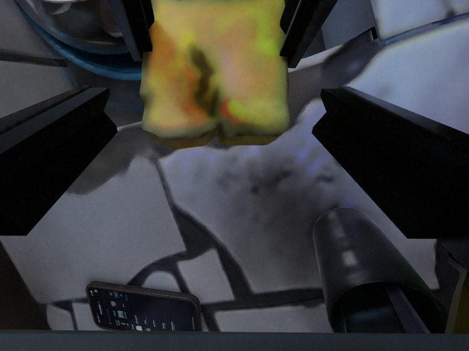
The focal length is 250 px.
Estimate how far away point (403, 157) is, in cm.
6.2
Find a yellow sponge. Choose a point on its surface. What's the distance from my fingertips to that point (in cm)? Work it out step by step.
Where the fingertips would meet: at (214, 99), depth ≈ 12.7 cm
Yellow sponge: at (219, 59), depth ≈ 14.1 cm
Ahead = object depth - fingertip depth = 14.1 - 12.7 = 1.4 cm
Right of the fingertips ≈ 0.3 cm
Down from the fingertips ≈ -2.8 cm
Straight-line distance = sqrt(ahead^2 + right^2 + down^2) = sqrt(1.4^2 + 0.3^2 + (-2.8)^2) = 3.1 cm
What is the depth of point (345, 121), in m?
0.092
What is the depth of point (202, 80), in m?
0.139
